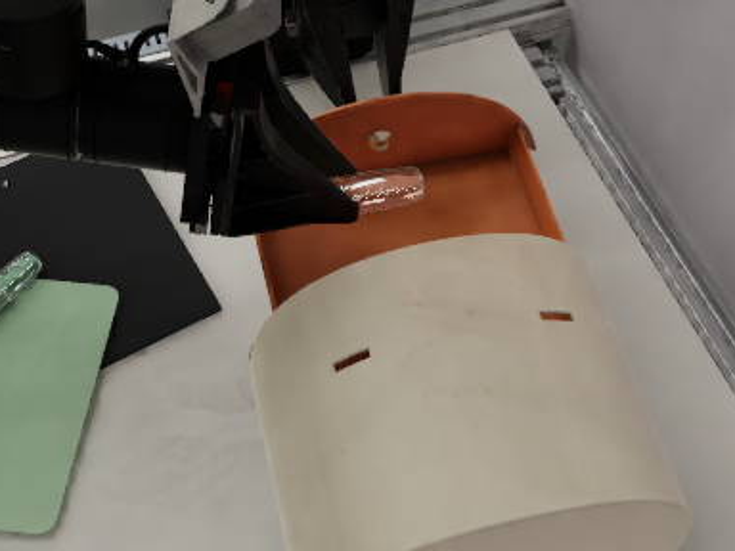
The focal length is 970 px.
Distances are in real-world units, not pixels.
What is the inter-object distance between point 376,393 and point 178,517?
292mm

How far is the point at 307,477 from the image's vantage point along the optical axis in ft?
1.69

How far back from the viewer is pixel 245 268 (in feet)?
2.79

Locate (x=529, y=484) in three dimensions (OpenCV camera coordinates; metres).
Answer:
(0.078, 0.101, 0.469)

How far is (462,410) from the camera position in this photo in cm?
49.1

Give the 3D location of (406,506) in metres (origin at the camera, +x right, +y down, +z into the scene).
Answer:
(0.019, 0.112, 0.473)

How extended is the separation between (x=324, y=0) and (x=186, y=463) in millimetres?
370

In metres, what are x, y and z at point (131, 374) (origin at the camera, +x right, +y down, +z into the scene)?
(-0.194, 0.081, 0.796)

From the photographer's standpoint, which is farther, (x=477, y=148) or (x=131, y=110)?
(x=477, y=148)

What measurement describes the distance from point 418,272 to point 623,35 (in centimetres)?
50.8

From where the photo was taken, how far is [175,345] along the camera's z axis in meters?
0.81

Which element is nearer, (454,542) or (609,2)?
(454,542)

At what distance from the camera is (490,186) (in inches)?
26.23

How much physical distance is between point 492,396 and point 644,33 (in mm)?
526

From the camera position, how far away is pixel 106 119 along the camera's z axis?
1.616ft

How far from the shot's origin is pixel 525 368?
1.657 ft

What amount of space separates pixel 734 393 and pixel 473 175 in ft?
1.01

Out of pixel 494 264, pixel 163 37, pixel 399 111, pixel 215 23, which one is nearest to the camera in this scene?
pixel 215 23

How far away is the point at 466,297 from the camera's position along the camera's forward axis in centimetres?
52.6

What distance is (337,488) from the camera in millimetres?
496

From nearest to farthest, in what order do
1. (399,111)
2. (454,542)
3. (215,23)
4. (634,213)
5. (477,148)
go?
1. (215,23)
2. (454,542)
3. (399,111)
4. (477,148)
5. (634,213)

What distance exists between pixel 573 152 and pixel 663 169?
3.59 inches

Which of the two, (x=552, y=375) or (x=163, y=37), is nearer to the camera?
(x=552, y=375)
